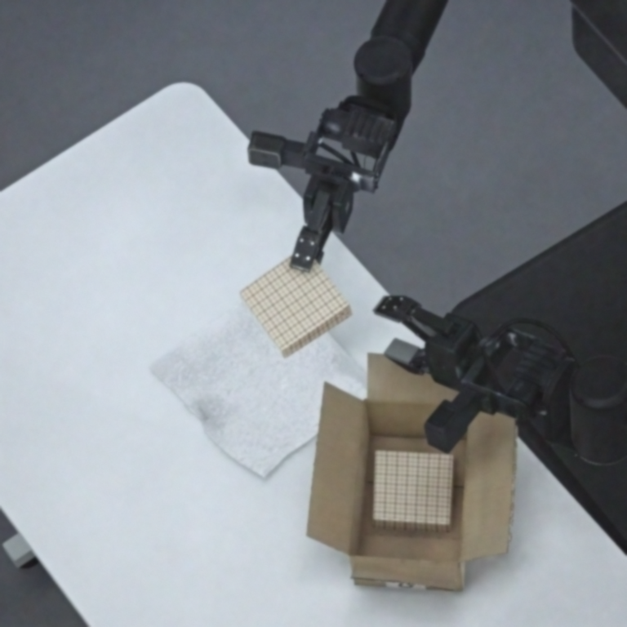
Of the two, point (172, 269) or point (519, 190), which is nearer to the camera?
point (172, 269)

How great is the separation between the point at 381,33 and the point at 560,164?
1237mm

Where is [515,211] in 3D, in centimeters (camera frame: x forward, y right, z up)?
(413.0, 36.8, 18.7)

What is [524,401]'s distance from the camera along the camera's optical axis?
2656 millimetres

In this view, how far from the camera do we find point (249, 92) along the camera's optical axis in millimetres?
4295

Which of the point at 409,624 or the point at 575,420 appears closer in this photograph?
the point at 575,420

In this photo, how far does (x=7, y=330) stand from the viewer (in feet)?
10.26

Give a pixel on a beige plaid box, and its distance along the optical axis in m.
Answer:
(293,311), 2.855 m

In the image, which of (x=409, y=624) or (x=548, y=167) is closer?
(x=409, y=624)

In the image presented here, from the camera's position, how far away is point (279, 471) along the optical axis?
2.99m

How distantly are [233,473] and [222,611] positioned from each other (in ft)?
0.65

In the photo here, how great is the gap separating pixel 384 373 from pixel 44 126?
1.56 meters

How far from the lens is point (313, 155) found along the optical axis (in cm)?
294.1

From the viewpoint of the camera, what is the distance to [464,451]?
297.3 cm

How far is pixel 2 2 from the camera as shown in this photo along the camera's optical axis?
174.68 inches

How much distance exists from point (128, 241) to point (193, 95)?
10.35 inches

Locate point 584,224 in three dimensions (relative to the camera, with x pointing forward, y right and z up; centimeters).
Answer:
(410.8, 49.1, 16.2)

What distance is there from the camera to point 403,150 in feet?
13.81
